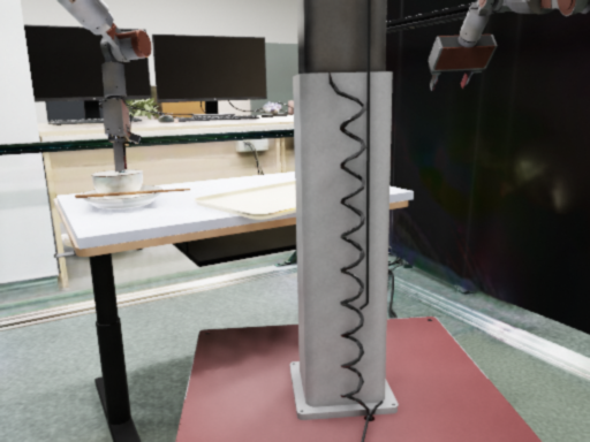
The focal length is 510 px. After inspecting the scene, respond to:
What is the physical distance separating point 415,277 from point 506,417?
1606 millimetres

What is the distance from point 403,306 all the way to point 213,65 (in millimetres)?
1775

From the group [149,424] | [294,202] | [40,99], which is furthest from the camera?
[40,99]

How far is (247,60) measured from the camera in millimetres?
3048

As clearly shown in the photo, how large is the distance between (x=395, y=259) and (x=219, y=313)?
41.82 inches

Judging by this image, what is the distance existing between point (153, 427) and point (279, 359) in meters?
0.52

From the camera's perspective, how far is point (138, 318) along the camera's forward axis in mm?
2059

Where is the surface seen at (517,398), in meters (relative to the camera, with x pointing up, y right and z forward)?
(-0.510, 0.639, 1.461)

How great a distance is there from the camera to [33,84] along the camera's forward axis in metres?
2.52

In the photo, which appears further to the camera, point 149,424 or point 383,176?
point 149,424

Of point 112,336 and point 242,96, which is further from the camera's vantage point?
point 242,96

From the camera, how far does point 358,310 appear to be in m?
0.82

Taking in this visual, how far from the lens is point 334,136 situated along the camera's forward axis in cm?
77.6

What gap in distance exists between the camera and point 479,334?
6.102ft

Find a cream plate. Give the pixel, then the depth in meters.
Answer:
[112, 203], 1.130 meters

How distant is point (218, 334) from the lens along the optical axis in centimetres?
119.1

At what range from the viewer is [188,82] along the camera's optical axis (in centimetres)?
290.6

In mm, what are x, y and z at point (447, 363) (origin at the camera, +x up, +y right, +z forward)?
(-291, 312, 1041)

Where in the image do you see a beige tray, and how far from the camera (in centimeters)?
(278, 198), 124.3 centimeters
